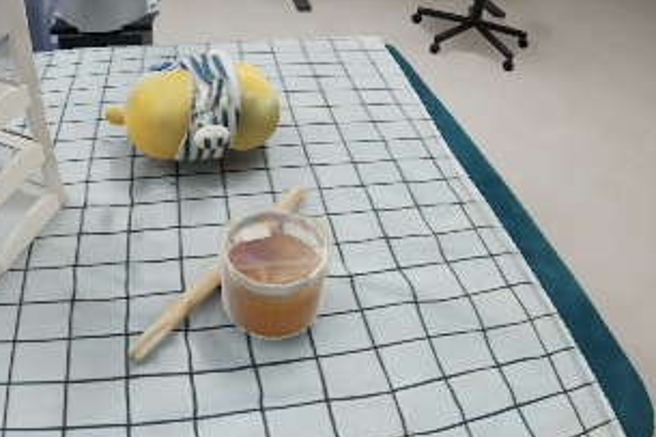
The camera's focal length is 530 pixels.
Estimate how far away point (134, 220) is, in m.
0.48
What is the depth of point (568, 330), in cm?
42.3
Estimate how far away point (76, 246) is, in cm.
44.7
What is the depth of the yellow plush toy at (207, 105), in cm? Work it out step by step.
Real span ≈ 15.4 cm
Edge pixels: (125, 127), (272, 88)
Apparent span = √((272 - 125)² + (127 - 88)²) = 152 px
Depth = focal length × real span / apparent span = 530 × 15.4 / 152 = 53.7 cm
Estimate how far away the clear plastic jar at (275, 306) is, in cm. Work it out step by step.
Real span ≈ 7.3 cm
Edge pixels: (224, 304), (320, 308)
Apparent span = √((320 - 224)² + (308 - 304)²) = 96 px
Depth = focal length × real span / apparent span = 530 × 7.3 / 96 = 40.3 cm
